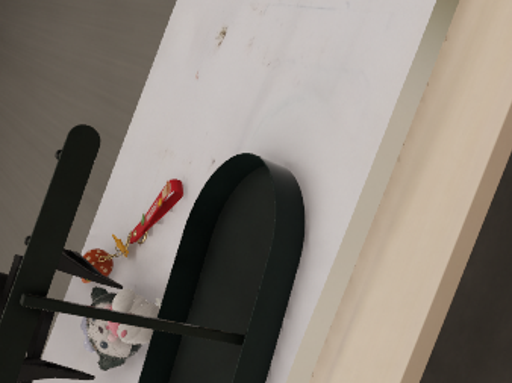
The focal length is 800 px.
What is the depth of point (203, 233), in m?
0.752
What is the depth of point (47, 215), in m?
0.549
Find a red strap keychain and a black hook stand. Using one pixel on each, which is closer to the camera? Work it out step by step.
Red strap keychain: pixel (159, 206), depth ≈ 84.1 cm
Black hook stand: pixel (215, 323), depth ≈ 70.5 cm
Depths: 70.5 < 84.1
Closer: black hook stand
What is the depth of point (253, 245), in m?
0.692
